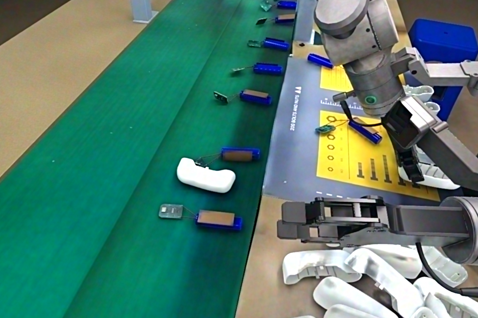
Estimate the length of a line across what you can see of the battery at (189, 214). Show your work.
Actual size ≈ 12.7 cm
Opposite edges: (159, 210), (241, 223)
Size in the image = sqrt((241 - 159)^2 + (223 - 210)^2) = 83 px
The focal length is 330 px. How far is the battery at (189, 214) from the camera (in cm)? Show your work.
Depth = focal length * actual size / size in the image = 330 * 12.7 / 83 = 50.5 cm
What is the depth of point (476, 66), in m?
0.401
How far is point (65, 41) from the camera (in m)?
0.888
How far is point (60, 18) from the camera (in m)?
0.991
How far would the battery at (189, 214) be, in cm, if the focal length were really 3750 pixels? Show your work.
Depth = focal length * actual size / size in the image = 3750 * 12.7 / 83 = 573.8 cm
